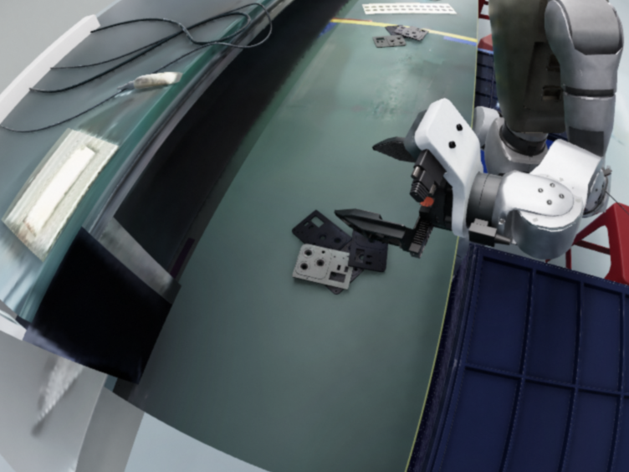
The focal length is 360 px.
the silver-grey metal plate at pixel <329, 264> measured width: 1.9 in
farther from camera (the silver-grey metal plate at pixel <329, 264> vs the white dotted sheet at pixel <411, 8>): the white dotted sheet
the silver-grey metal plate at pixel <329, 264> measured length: 2.9 in
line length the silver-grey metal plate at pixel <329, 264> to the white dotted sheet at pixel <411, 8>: 33.4 in
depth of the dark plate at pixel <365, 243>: 18.8 in
